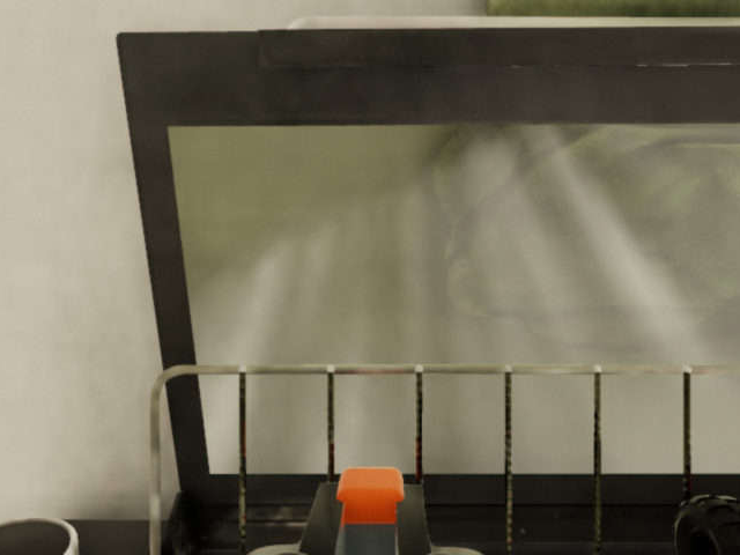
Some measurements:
1. Length of the straight line joining the surface at column 154, row 504 and the surface at column 75, row 549? (Unit: cm)
Approx. 4.6 centimeters
2. What distance is the surface at column 75, row 549 from the camera at? (Unit: cm)
Approx. 17.8 centimeters
3. Depth reading at the surface at column 349, row 38? (Unit: cm)
Approx. 15.6 centimeters
4. Guess how far the surface at column 688, row 458 is from the lens. (Unit: cm)
Approx. 14.8 centimeters
5. farther from camera: the surface at column 154, row 504 or the surface at column 507, row 1?
The surface at column 507, row 1
6. Find the distance between the surface at column 138, row 12 and the camera. (Unit: cm)
Approx. 23.3 centimeters
7. I'd like the distance from the camera to the surface at column 111, row 273. (Unit: cm)
Approx. 23.8 centimeters
